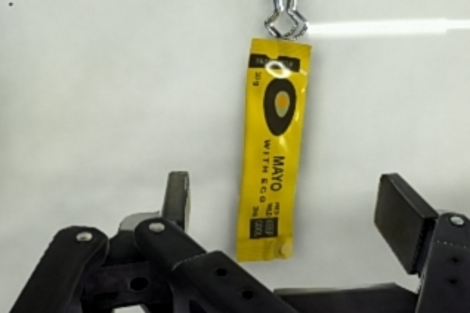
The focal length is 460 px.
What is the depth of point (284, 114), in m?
0.197
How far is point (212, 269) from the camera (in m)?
0.091
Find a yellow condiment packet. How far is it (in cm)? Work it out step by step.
Pixel: (277, 77)
Opposite edges: (244, 149), (299, 155)
Size in the image = sqrt((299 - 244)^2 + (155 - 149)^2) = 55 px
True size: about 2.5 cm
Depth = focal length * true size / size in the image = 460 * 2.5 / 55 = 20.9 cm
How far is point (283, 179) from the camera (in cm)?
20.4
